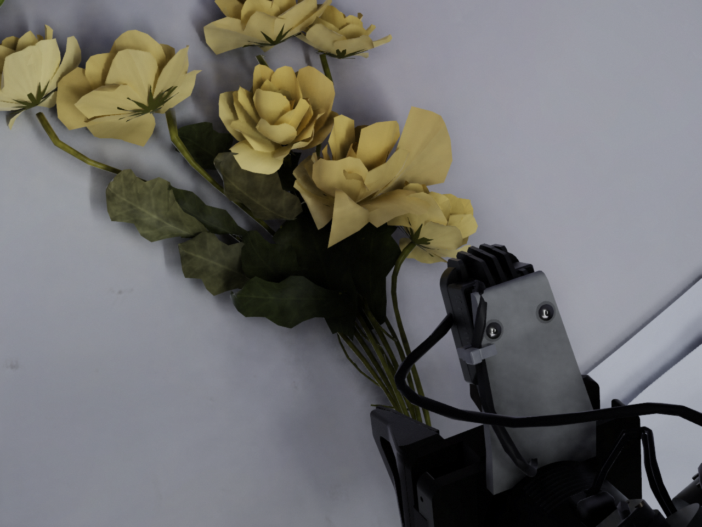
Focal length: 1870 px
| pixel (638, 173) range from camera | 996 mm |
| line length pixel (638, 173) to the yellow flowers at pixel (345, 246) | 189 mm |
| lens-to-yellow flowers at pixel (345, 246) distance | 897 mm |
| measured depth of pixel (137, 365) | 899 mm |
